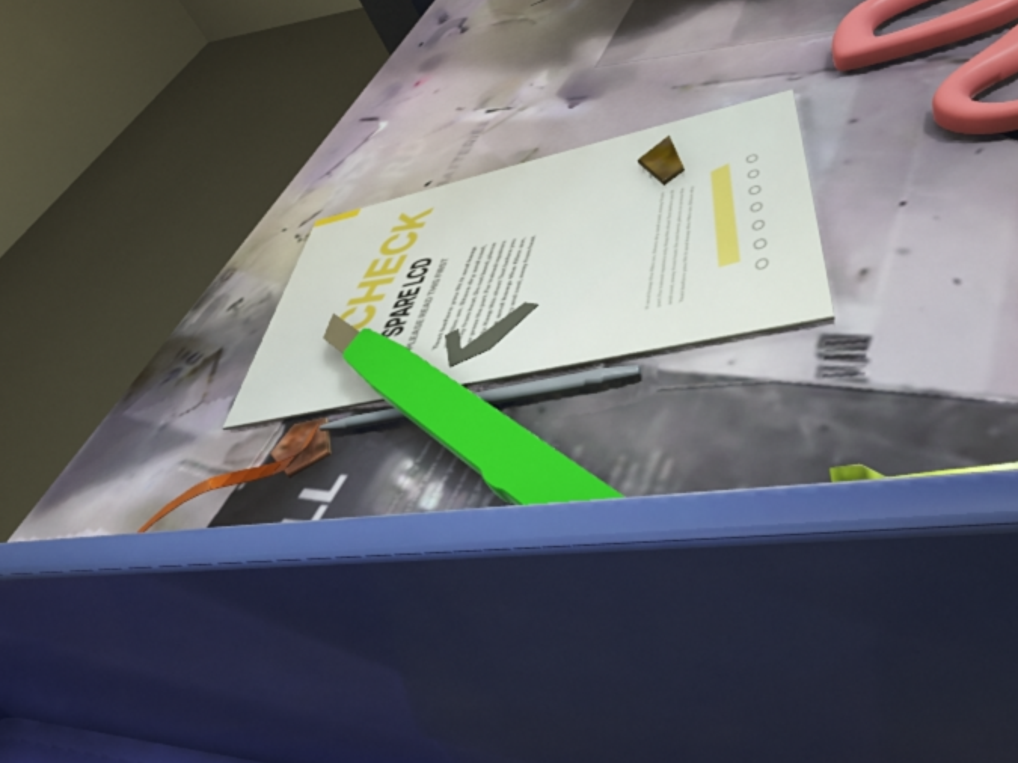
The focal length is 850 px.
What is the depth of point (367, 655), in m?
0.148
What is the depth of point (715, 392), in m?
0.218
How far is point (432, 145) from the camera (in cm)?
36.3
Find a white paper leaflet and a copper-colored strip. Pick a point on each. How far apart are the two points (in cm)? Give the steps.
White paper leaflet: pixel (460, 294), depth: about 28.3 cm
Copper-colored strip: pixel (291, 450), depth: about 26.5 cm
Offset across the image: about 7.1 cm
Depth offset = 28.3 - 26.5 = 1.8 cm
Total distance = sqrt(offset across the image^2 + depth offset^2) = sqrt(7.1^2 + 1.8^2) = 7.3 cm
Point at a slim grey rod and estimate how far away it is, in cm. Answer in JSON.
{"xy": [486, 395], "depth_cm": 24.3}
